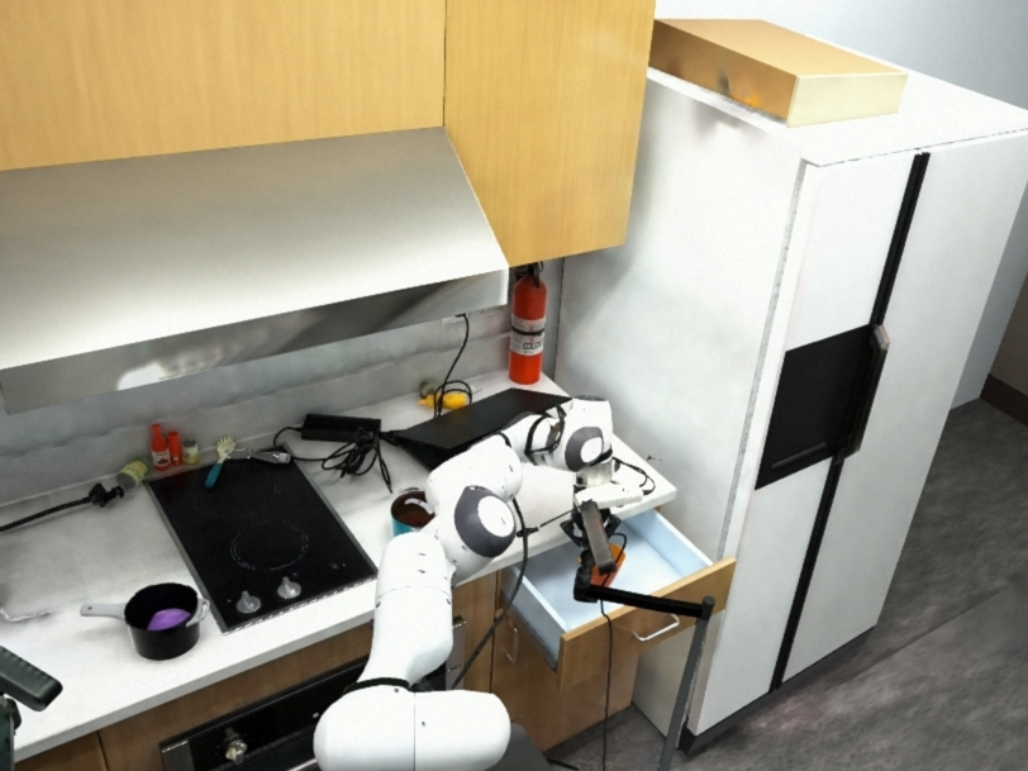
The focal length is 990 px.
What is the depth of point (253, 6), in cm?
144.7
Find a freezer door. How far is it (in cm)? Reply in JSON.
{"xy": [838, 200], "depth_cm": 186.1}
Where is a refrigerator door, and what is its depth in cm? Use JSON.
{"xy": [943, 205], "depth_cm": 210.8}
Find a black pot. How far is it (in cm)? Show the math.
Location: (153, 594)
Edges: (139, 590), (160, 660)
Apparent size = sqrt((160 - 139)^2 + (660 - 590)^2) = 73 px
Real size: about 12.8 cm
Distance from the camera = focal length * real size / apparent size = 990 * 12.8 / 73 = 173.6 cm
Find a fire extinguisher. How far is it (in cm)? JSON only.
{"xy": [523, 347], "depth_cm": 248.3}
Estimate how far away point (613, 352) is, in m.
2.441
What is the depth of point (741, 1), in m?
2.479
